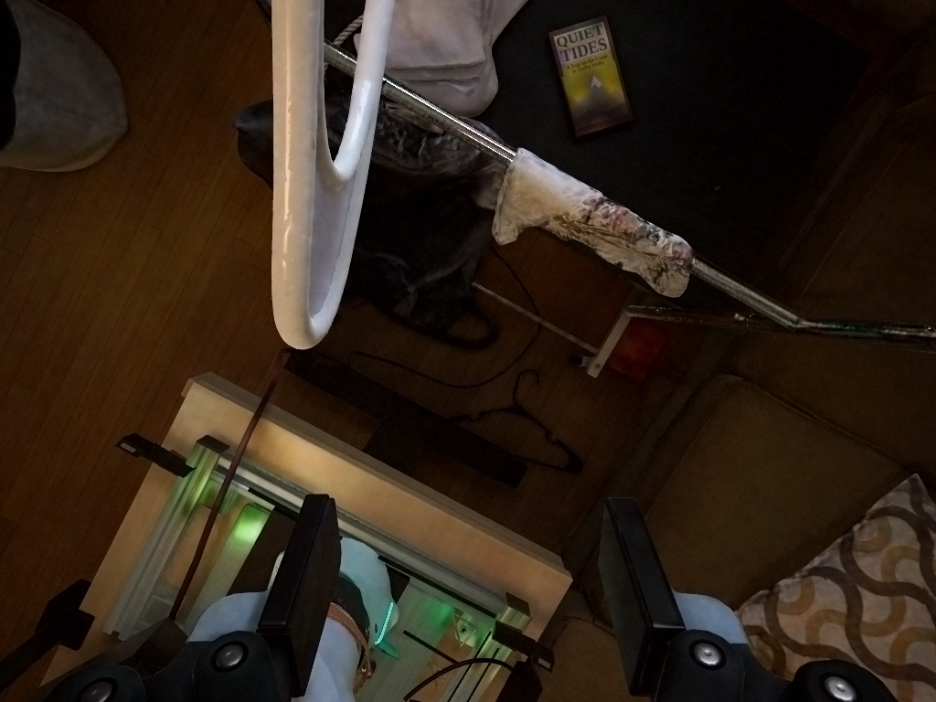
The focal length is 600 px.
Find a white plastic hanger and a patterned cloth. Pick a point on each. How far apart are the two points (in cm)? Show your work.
White plastic hanger: pixel (312, 199), depth ≈ 10.4 cm
Patterned cloth: pixel (525, 202), depth ≈ 74.3 cm
Difference in the image plane ≈ 18.5 cm
Depth difference = 74.3 - 10.4 = 63.9 cm
Total distance = √(difference in the image plane² + depth difference²) = √(18.5² + 63.9²) = 66.5 cm
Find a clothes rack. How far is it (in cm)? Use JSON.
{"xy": [924, 340], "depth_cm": 51.0}
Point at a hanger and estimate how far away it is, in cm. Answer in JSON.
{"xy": [574, 461], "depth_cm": 160.6}
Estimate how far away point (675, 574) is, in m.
1.19
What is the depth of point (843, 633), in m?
1.02
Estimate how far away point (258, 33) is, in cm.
149.5
